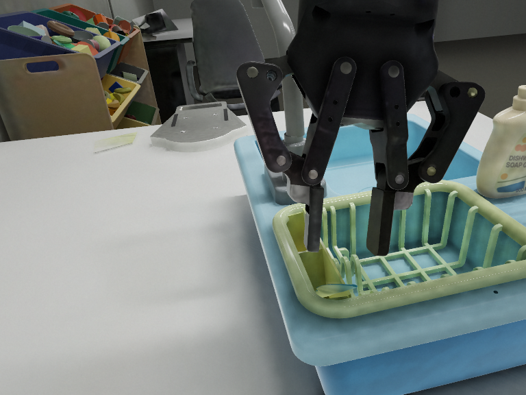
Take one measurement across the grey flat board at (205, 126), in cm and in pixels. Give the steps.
Real span ≈ 18.6 cm
Endpoints: (154, 132), (243, 122)
Span in pixels = √((243 − 154)² + (132 − 122)²) = 90 px
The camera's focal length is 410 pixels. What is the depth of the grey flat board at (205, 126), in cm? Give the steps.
Distance from the camera = focal length × real span ÷ span in pixels = 410 × 18.6 ÷ 90 = 84.7 cm
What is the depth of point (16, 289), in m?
0.47
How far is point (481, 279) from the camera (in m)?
0.27
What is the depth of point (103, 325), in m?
0.41
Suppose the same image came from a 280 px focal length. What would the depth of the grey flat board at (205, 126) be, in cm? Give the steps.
Distance from the camera = focal length × real span ÷ span in pixels = 280 × 18.6 ÷ 90 = 57.9 cm
